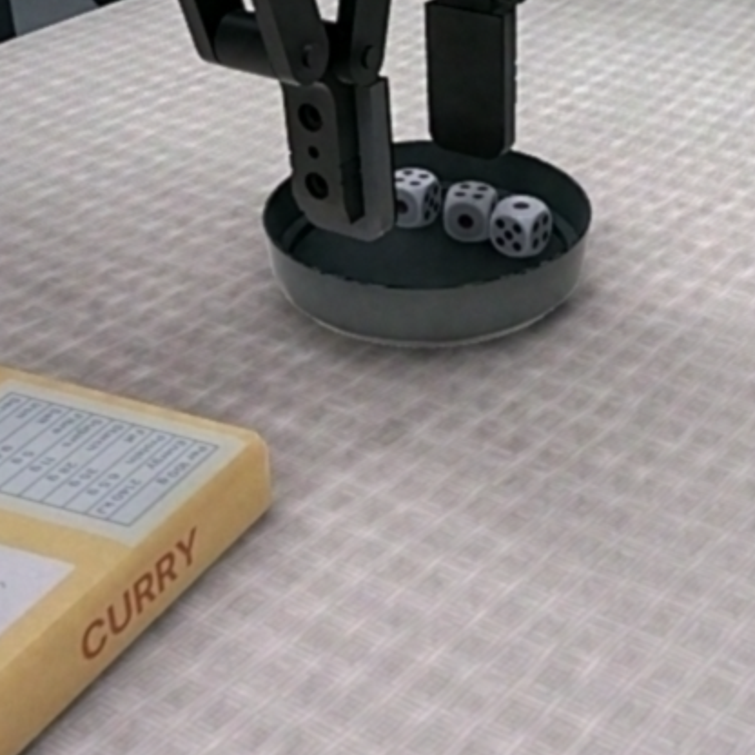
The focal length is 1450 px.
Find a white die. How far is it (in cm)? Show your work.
Pixel: (521, 236)
Edges: (490, 226), (551, 226)
Size in the image = 551 - 490 = 61 px
Real size ≈ 1.6 cm
Distance from the camera = focal length * real size / size in the image = 1450 * 1.6 / 61 = 38.0 cm
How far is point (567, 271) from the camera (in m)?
0.346
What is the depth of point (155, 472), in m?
0.266
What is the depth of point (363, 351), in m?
0.339
